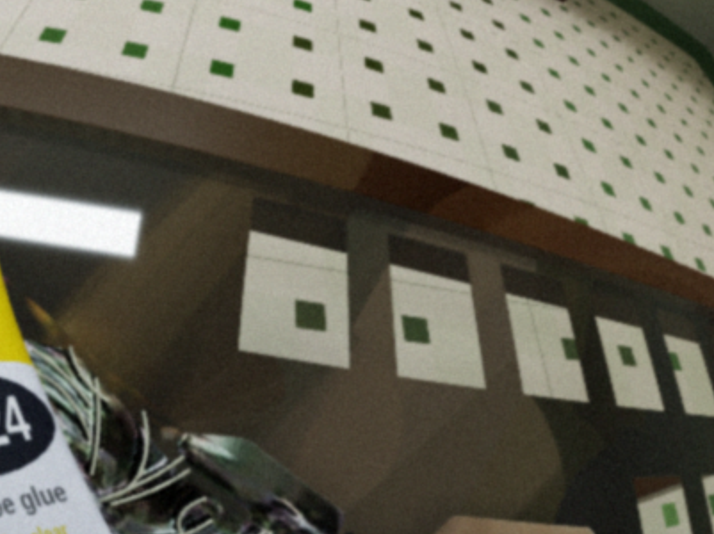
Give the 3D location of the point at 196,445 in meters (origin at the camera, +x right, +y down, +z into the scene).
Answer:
(-0.046, 0.050, 0.151)

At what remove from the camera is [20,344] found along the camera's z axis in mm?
132

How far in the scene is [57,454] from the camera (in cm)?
12.4

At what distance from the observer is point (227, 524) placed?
0.143 m

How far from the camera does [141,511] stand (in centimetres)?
13.4

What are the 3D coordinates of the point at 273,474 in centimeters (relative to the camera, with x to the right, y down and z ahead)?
(-2.5, 5.9, 15.6)

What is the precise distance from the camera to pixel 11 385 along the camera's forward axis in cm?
12.3

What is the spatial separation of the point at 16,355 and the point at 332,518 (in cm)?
9.9

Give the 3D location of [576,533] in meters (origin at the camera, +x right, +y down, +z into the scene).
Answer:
(0.078, 0.095, 0.178)

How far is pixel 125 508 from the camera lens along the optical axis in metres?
0.133

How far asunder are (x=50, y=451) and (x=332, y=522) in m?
0.081

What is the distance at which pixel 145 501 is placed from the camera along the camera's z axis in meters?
0.136

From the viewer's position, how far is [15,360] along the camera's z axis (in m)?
0.128

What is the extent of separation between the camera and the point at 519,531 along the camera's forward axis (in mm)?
169
